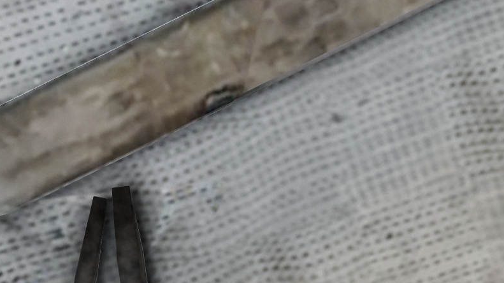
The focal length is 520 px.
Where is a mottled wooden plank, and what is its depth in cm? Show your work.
Location: (243, 53)
Opposite edges: (203, 4), (248, 96)
Apparent size = √((248 - 203)² + (96 - 4)²) = 102 px
Real size ≈ 3.7 cm
Depth = focal length × real size / apparent size = 520 × 3.7 / 102 = 18.9 cm
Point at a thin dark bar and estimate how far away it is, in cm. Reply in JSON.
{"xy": [127, 241], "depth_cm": 19.6}
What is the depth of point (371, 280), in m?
0.208
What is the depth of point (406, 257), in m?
0.208
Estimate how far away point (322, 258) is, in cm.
20.7
